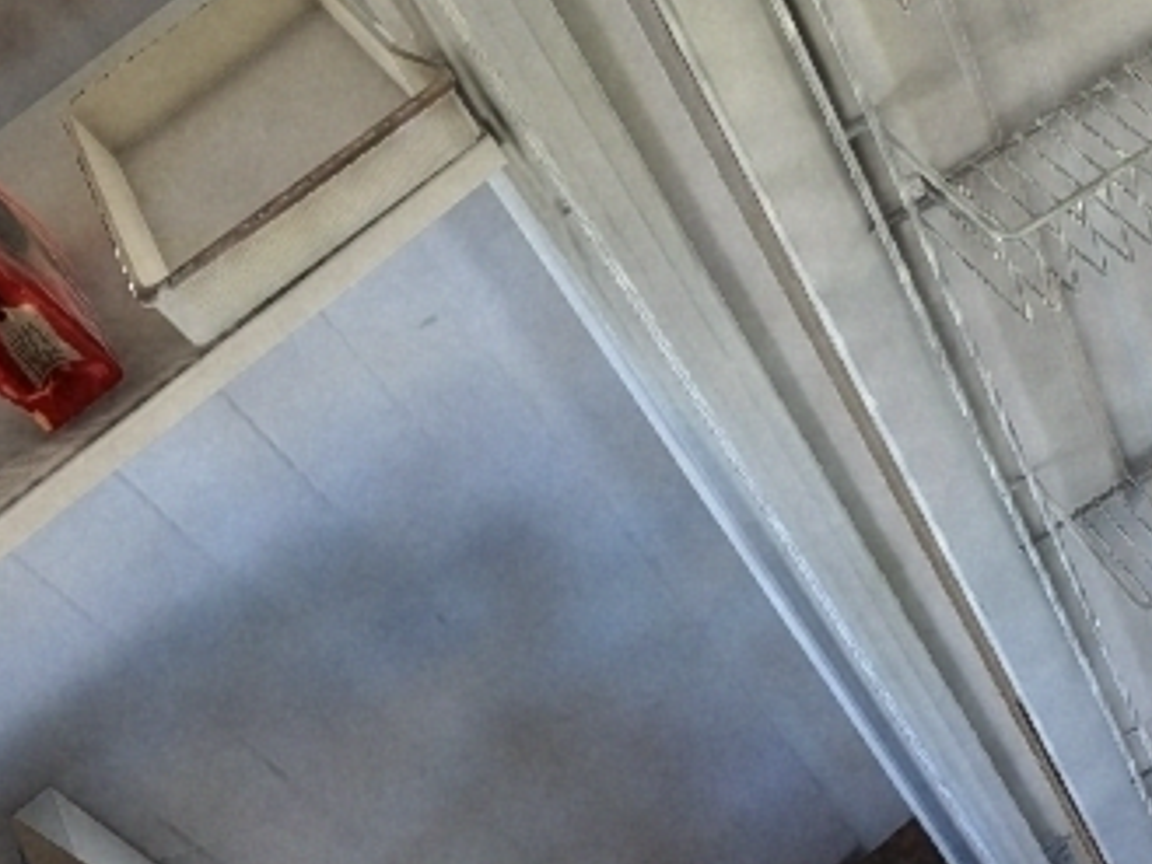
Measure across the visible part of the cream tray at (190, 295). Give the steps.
True size ≈ 15.7 cm
Edges: (112, 241), (386, 35)
Apparent size = sqrt((386 - 112)^2 + (241 - 35)^2) = 343 px
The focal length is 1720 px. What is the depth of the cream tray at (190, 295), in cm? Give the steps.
Distance = focal length * true size / apparent size = 1720 * 15.7 / 343 = 78.7 cm
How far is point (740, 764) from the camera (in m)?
1.607
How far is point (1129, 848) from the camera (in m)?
1.332
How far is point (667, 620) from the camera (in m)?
1.465
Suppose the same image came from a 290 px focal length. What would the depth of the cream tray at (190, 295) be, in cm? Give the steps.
Distance = focal length * true size / apparent size = 290 * 15.7 / 343 = 13.3 cm
